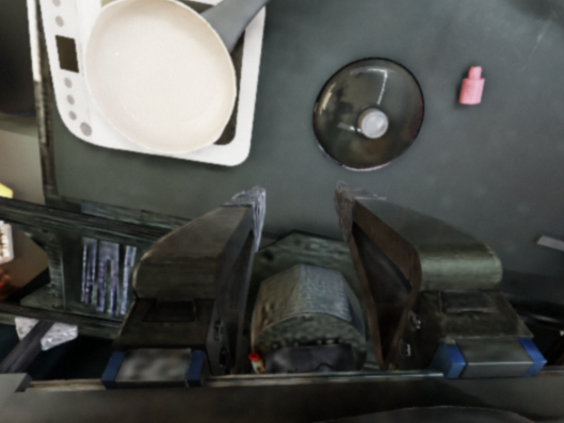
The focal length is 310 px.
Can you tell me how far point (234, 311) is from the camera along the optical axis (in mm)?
106

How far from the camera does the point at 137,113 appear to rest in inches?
10.83

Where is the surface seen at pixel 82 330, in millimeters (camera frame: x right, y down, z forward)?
(-277, 165, 444)

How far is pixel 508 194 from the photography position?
1.169 ft

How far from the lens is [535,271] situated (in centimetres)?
41.2

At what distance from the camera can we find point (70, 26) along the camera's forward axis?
0.251 m

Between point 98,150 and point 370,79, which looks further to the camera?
point 98,150

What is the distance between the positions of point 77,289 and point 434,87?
0.504 metres

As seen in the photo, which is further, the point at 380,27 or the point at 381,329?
the point at 380,27

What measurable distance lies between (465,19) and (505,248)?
0.938ft

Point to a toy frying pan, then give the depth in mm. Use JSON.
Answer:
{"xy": [162, 107], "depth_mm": 275}

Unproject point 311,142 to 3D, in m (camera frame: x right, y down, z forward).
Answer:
(0.033, -0.075, 0.327)

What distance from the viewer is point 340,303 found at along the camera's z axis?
32.6cm

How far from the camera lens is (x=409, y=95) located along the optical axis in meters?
0.293

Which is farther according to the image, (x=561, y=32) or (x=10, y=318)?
(x=10, y=318)

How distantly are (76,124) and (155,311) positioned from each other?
0.967 feet

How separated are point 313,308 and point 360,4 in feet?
0.949

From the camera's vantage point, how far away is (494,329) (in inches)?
2.55
